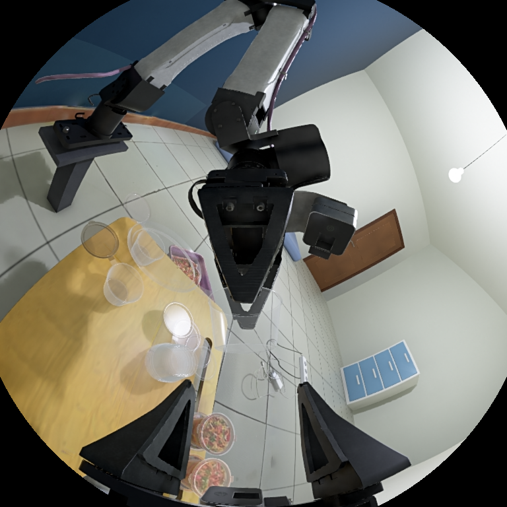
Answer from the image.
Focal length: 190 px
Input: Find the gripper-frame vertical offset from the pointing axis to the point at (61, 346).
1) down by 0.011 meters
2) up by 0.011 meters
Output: 1) down by 0.011 meters
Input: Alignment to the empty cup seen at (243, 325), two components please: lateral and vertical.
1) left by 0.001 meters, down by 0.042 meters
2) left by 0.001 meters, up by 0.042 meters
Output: 2) left by 0.001 meters, up by 0.042 meters
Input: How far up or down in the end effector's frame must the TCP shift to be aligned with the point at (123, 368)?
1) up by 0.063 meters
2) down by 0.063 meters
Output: 2) down by 0.063 meters
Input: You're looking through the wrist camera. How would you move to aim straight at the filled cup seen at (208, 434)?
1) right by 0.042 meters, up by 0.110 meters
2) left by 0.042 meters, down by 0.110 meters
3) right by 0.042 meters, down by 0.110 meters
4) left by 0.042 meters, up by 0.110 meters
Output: 2) left by 0.042 meters, down by 0.110 meters
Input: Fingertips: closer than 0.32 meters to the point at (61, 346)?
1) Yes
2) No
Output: 1) Yes
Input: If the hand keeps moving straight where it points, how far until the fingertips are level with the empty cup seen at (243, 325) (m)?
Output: 0.015 meters
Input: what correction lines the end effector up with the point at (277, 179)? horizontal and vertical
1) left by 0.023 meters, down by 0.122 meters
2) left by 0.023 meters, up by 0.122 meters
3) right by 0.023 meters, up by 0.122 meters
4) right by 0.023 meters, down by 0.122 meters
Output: 3) right by 0.023 meters, up by 0.122 meters
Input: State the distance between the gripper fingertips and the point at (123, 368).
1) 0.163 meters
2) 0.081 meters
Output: 1) 0.163 meters
